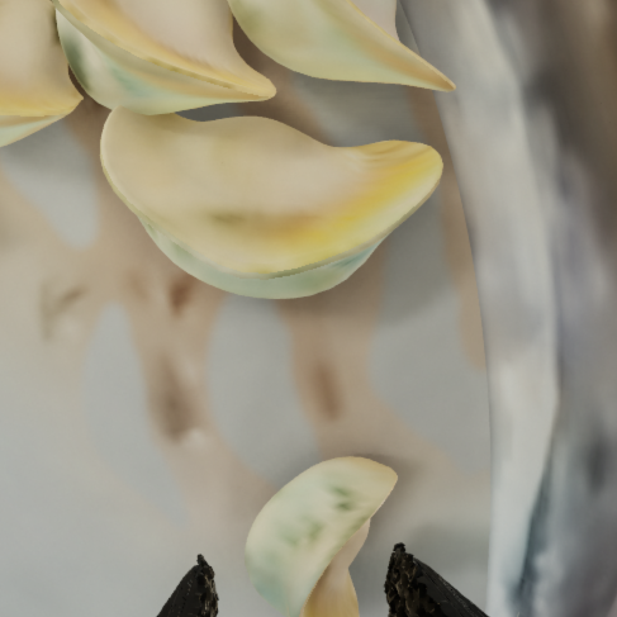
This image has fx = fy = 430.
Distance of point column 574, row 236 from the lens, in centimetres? ~6.7 cm.
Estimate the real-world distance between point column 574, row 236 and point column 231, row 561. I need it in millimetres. ~115 mm.
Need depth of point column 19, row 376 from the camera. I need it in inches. ~3.3 in.
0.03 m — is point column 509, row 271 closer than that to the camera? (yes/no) No.
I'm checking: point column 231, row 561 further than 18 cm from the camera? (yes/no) No.
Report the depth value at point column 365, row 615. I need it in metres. ~0.118 m.
